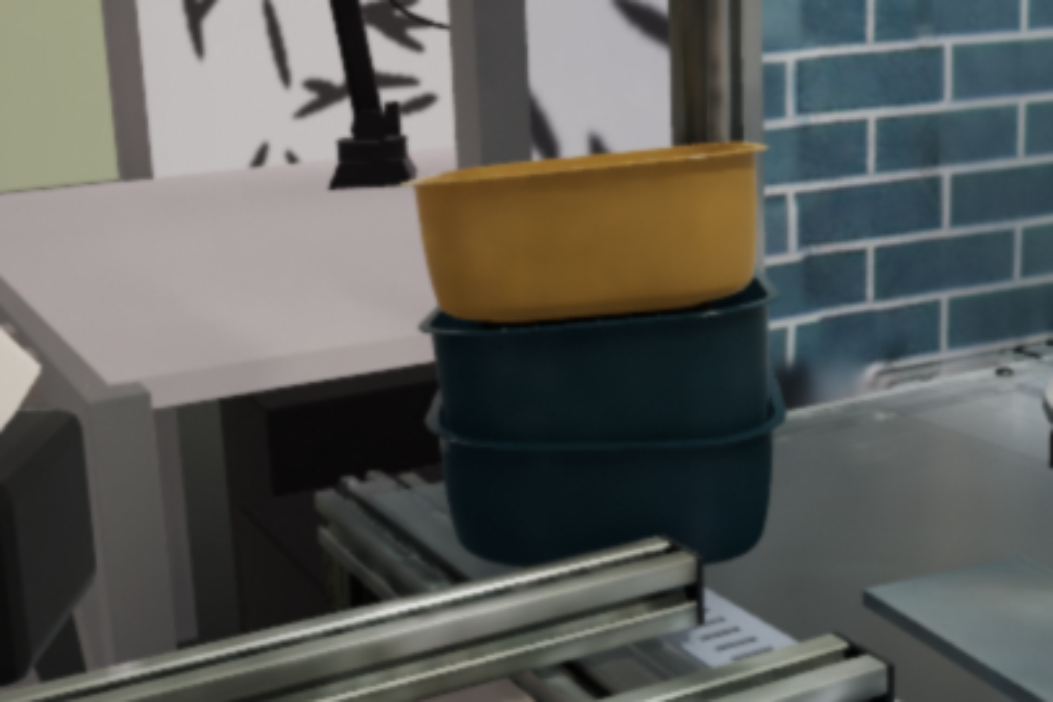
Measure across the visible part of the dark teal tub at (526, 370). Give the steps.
Actual size ~ 14.6 cm
Edge pixels: (439, 388), (769, 348)
Size in pixels = sqrt((769 - 439)**2 + (388 - 348)**2) = 332 px
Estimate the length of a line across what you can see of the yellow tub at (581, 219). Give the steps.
Actual size ~ 14.5 cm
Edge pixels: (424, 252), (756, 219)
Size in pixels = sqrt((756 - 424)**2 + (252 - 219)**2) = 334 px
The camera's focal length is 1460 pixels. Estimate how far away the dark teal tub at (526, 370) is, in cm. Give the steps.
Distance = focal length * actual size / size in pixels = 1460 * 14.6 / 332 = 64.2 cm
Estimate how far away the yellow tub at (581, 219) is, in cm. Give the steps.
Distance = focal length * actual size / size in pixels = 1460 * 14.5 / 334 = 63.4 cm
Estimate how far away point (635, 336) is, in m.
0.62
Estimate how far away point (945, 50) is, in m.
0.92
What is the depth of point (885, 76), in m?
0.91
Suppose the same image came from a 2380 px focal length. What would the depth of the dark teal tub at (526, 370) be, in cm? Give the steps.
Distance = focal length * actual size / size in pixels = 2380 * 14.6 / 332 = 104.7 cm
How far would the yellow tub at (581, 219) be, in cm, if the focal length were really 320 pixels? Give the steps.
Distance = focal length * actual size / size in pixels = 320 * 14.5 / 334 = 13.9 cm
